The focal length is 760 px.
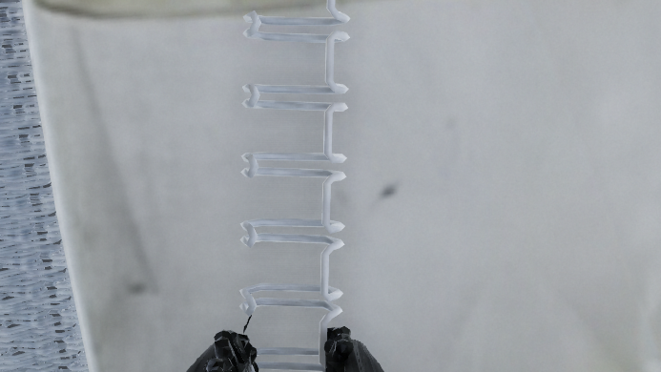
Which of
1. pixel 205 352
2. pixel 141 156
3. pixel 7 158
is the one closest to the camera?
pixel 205 352

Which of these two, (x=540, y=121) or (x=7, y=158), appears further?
(x=7, y=158)

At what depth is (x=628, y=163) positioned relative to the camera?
0.134 m

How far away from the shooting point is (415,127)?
131 millimetres

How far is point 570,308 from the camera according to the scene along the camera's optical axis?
13.7cm

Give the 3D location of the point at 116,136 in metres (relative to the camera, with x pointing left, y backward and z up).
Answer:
(0.035, -0.126, 0.008)

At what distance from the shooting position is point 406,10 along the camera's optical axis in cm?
12.8

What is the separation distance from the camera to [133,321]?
5.11 inches

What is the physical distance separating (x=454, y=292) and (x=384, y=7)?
51 mm

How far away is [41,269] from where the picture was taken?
223 mm

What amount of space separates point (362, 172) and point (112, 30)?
47mm

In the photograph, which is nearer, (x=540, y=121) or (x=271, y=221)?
(x=271, y=221)

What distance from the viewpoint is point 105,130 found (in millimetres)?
125

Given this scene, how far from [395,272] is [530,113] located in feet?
0.119

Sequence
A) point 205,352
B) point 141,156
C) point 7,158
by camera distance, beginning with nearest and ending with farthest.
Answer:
point 205,352, point 141,156, point 7,158

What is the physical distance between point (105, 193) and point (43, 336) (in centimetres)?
11.6

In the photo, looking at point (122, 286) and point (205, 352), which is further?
point (122, 286)

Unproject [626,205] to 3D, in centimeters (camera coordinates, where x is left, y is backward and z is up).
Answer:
(-5.3, -13.5, -0.3)

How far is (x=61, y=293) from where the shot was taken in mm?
221

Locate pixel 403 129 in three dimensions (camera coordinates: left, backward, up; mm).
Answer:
(-13, -130, 10)

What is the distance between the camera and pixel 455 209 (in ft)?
0.435
